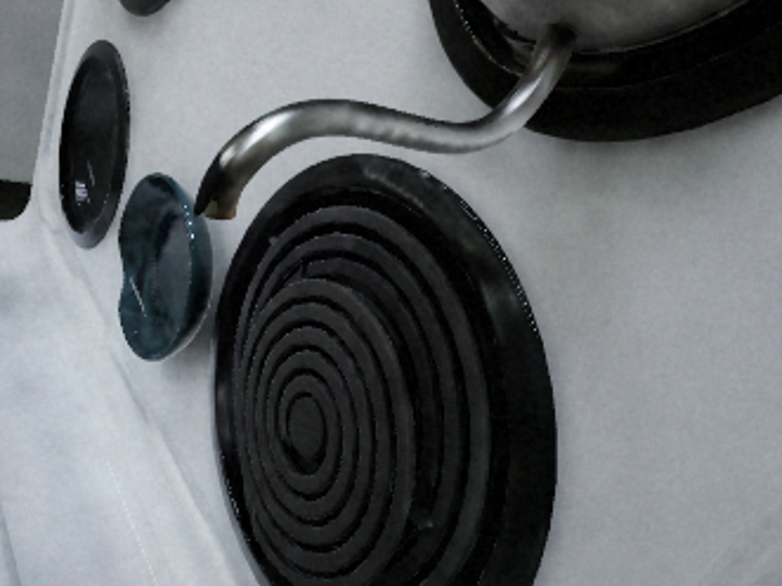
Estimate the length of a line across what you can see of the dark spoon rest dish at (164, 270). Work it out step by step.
True size ≈ 11.6 cm
Opposite edges: (166, 175), (166, 359)
Size in pixels = 359 - 175 = 184 px
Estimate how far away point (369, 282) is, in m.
0.27
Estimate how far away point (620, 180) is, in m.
0.20
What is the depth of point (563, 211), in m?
0.21
